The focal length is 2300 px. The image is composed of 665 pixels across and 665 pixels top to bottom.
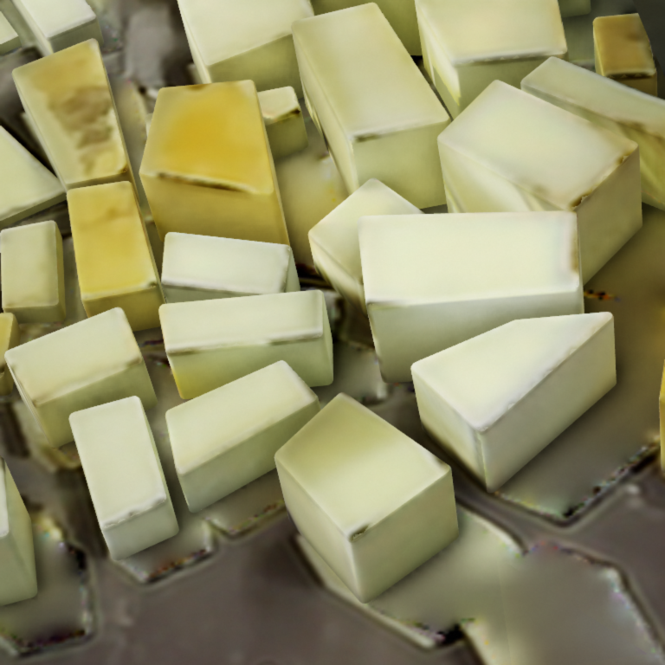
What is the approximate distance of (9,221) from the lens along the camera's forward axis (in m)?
0.602

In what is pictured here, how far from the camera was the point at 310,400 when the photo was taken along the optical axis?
0.537m

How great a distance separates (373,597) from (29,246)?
0.450 ft

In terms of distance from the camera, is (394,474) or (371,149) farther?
(371,149)

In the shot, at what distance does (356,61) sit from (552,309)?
3.53 inches

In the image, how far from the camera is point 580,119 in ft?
1.829

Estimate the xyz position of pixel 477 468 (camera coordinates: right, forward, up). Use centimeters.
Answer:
(3.3, 53.1, -3.1)

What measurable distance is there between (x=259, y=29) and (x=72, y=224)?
0.236ft

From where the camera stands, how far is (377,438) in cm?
51.5

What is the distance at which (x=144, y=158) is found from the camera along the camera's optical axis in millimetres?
573

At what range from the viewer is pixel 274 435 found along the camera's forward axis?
1.762 feet

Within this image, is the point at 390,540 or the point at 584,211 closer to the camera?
the point at 390,540

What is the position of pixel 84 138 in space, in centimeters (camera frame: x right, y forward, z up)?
(-6.5, 59.8, 5.0)

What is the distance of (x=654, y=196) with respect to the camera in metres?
0.574

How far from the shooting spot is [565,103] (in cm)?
56.6

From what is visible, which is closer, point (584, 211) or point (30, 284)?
point (584, 211)

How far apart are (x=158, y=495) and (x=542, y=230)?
109 mm
